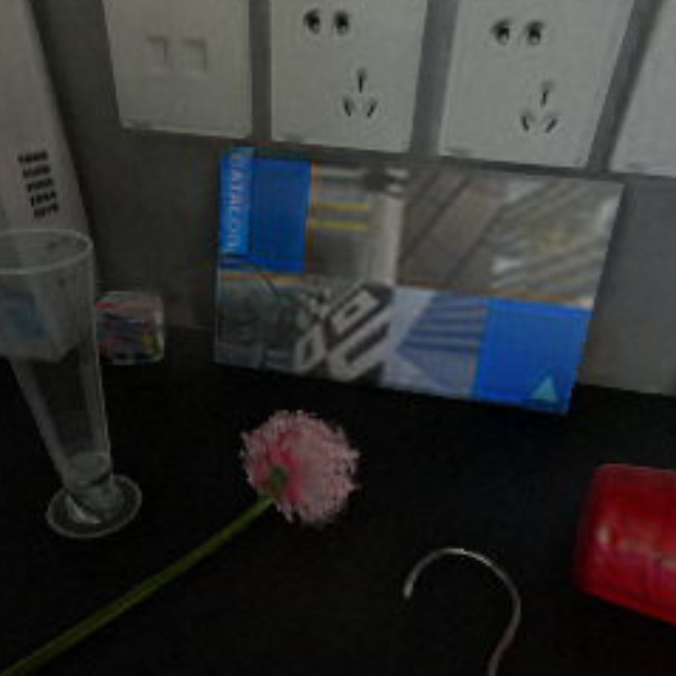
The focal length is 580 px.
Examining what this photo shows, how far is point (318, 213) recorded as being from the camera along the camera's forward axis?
1.325ft

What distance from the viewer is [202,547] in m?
0.27

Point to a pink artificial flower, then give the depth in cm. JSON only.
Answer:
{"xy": [301, 448], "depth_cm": 28.1}

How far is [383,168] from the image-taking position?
0.39m

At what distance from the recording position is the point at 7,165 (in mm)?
365

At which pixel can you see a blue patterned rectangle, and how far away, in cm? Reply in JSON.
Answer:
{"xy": [510, 298], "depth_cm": 39.1}

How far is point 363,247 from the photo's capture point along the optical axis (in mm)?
402

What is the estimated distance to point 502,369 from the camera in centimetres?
39.7

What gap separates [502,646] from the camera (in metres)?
0.23

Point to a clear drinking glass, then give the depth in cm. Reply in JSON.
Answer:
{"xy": [49, 329], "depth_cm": 22.7}
